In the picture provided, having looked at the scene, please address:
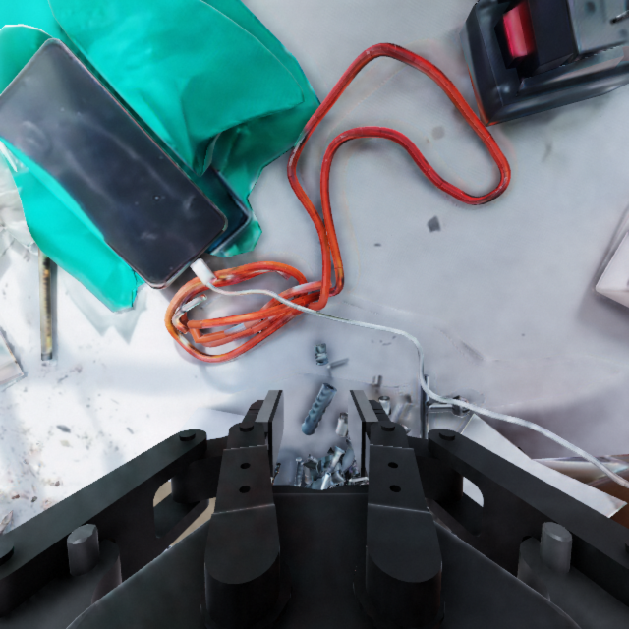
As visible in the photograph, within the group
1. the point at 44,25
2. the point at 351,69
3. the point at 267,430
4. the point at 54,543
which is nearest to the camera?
the point at 54,543

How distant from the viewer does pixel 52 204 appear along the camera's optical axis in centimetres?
22.2

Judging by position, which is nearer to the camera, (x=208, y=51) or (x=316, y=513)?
(x=316, y=513)

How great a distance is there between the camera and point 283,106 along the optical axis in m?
0.21

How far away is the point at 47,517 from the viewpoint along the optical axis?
6.7 cm

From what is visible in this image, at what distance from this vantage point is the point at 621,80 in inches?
8.07

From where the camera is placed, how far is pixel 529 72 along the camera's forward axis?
0.619 feet

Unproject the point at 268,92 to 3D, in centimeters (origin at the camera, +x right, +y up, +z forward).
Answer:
(-3.1, 15.0, 20.7)

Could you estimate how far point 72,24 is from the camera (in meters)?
0.20

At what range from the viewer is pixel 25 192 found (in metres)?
0.22

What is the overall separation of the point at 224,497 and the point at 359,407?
2.86 inches

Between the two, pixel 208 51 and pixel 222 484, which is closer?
pixel 222 484

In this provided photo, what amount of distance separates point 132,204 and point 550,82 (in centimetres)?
28.5

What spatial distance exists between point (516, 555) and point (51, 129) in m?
0.31

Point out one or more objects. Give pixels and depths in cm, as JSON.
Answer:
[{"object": "brass rod", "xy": [45, 307], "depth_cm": 23.5}, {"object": "white charging cable", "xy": [200, 269], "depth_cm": 21.9}, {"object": "black mobile phone", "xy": [161, 240], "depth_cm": 21.7}, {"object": "orange coiled cable", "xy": [227, 277], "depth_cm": 22.5}, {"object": "ribbed wall plug", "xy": [321, 407], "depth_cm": 23.6}]

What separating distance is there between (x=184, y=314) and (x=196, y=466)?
16.0 cm

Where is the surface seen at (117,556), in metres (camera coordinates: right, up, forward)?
(-0.042, -0.052, 0.066)

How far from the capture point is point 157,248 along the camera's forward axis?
218 millimetres
